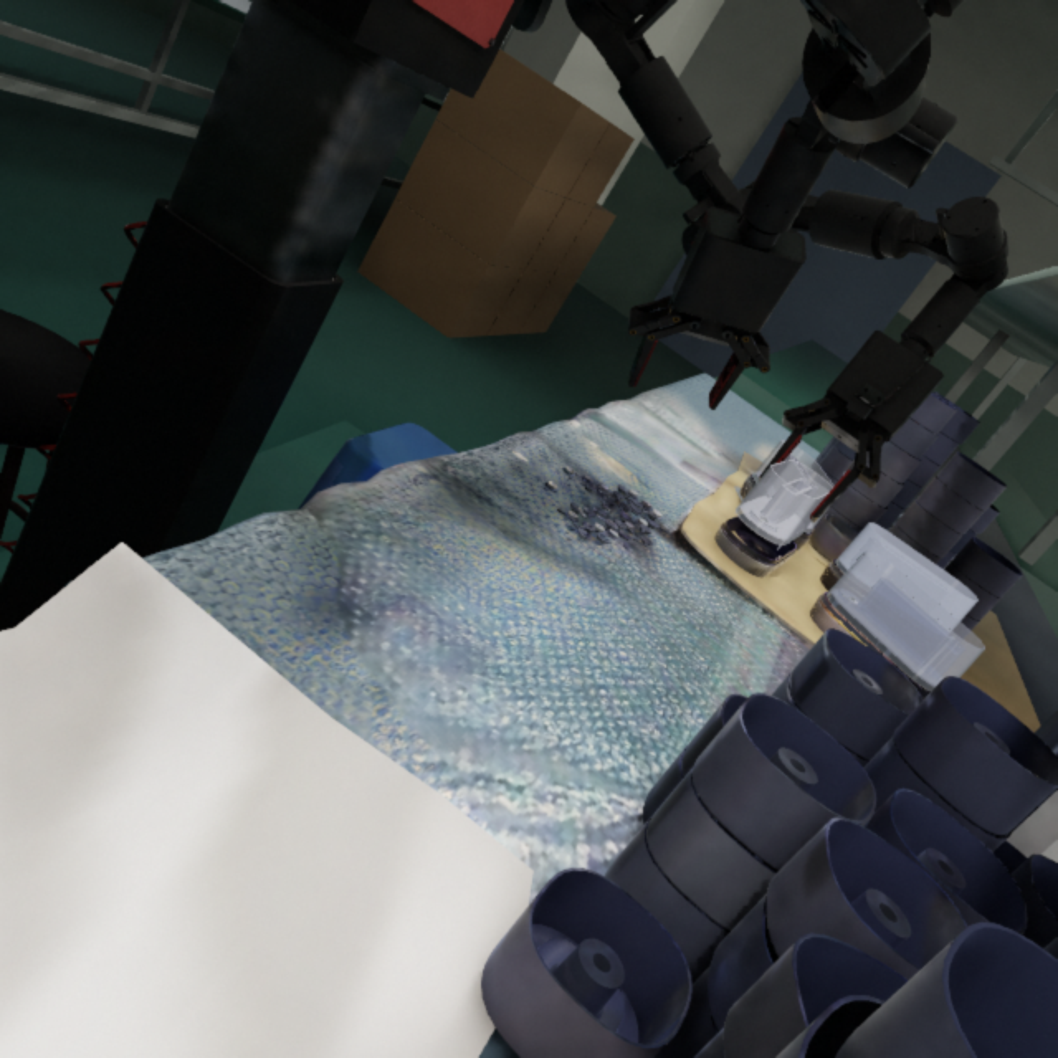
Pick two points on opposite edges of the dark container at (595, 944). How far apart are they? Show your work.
Actual size ≈ 9.1 cm
Opposite edges: (516, 1052), (652, 916)
Size in the image = sqrt((652 - 516)^2 + (1052 - 916)^2) = 192 px
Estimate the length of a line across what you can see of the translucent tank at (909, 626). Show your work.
Actual size ≈ 16.0 cm
Opposite edges: (846, 571), (963, 674)
Size in the image = sqrt((963 - 846)^2 + (674 - 571)^2) = 156 px
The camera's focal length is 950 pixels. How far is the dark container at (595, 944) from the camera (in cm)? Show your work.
Distance from the camera = focal length * actual size / size in the image = 950 * 9.1 / 192 = 45.0 cm
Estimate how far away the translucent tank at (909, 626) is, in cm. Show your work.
Distance from the camera = focal length * actual size / size in the image = 950 * 16.0 / 156 = 97.4 cm
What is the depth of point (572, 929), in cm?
47.2
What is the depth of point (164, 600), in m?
0.513
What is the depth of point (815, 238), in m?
1.253
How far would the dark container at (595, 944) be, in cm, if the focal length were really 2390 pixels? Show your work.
Distance from the camera = focal length * actual size / size in the image = 2390 * 9.1 / 192 = 113.3 cm
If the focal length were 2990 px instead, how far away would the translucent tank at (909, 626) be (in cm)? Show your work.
Distance from the camera = focal length * actual size / size in the image = 2990 * 16.0 / 156 = 306.7 cm
